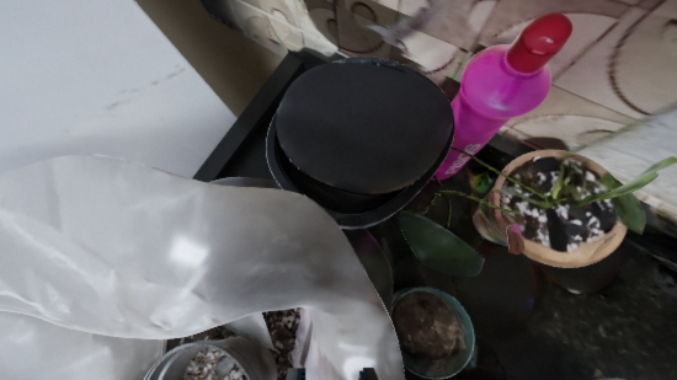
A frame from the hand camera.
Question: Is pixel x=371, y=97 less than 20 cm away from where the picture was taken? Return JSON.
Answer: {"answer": false}

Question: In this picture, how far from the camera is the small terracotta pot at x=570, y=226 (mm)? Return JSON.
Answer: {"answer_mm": 289}

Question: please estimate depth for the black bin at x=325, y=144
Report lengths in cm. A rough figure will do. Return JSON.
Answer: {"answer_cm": 26}

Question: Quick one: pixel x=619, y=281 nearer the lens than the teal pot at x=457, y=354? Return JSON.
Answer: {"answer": false}

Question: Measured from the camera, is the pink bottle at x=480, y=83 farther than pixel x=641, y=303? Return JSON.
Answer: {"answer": false}

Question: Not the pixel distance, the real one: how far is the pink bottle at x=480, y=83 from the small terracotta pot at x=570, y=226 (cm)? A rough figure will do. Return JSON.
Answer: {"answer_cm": 18}

